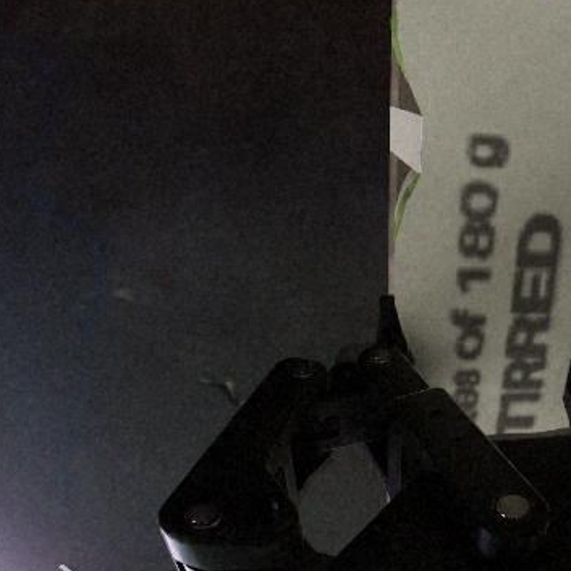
The distance from the camera to the surface at <261, 254> exceeds that to the surface at <461, 233> by 10 in.
The surface at <156, 285> lies at roughly 15 in from the camera.
The camera's distance to the surface at <337, 300> comes out to 14 in.
